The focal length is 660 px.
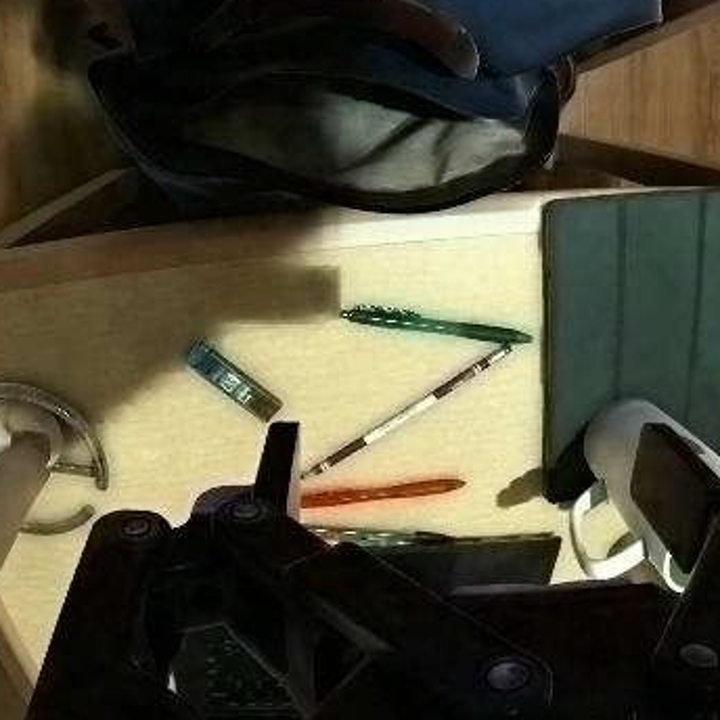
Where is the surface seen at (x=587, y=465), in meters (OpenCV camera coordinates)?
(0.187, 0.088, 0.517)

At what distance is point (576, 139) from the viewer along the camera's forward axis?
1077 mm

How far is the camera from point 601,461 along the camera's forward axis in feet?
1.529

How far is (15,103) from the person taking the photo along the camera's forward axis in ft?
3.303

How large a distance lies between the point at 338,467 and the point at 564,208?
254 mm

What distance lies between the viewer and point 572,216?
43.1cm

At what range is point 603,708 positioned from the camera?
71 mm

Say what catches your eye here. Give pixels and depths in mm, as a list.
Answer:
- metal paper towel holder [84, 471]: 466 mm
- dark green slab [689, 291]: 465 mm
- red pen [388, 492]: 505 mm
- dark backpack [212, 122]: 356 mm

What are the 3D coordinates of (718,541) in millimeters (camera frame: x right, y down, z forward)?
(58, 30, 94)

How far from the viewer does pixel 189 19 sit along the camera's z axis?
0.291 meters

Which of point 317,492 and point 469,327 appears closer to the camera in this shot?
point 469,327

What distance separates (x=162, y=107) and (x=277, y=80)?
3.67 inches

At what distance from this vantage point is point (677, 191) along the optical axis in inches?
17.08

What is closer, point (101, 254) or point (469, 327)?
point (101, 254)

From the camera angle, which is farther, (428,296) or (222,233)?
(428,296)

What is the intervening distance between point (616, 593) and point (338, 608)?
4.4 cm

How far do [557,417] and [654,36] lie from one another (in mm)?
340

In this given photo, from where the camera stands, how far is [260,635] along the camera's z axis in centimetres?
11.2
